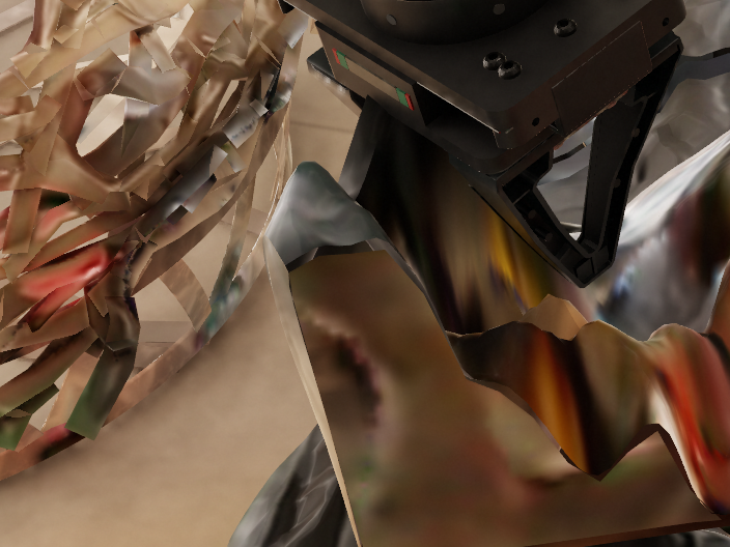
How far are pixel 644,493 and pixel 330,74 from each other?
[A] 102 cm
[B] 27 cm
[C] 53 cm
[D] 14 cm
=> D
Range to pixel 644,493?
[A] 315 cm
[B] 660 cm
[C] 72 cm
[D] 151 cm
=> C
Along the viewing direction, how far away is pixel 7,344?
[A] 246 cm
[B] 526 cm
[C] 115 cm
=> C
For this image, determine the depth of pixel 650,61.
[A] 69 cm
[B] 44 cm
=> A
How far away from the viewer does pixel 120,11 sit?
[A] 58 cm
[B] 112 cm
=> B
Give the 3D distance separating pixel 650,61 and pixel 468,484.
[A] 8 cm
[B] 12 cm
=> B
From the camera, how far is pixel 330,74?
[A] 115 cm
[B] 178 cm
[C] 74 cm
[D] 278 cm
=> C
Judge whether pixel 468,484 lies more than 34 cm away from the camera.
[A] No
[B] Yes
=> B
